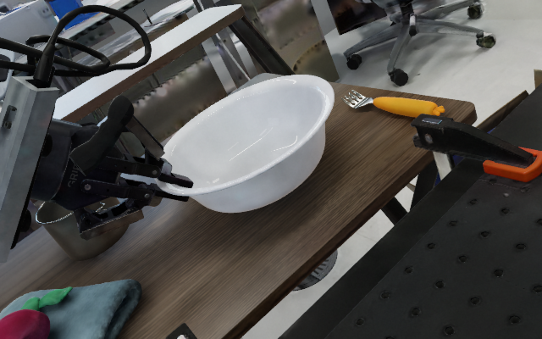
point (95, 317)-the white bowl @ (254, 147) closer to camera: Point (95, 317)
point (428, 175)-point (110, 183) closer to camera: Point (110, 183)
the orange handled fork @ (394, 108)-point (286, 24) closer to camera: The orange handled fork @ (394, 108)
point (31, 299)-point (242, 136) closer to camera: Point (31, 299)
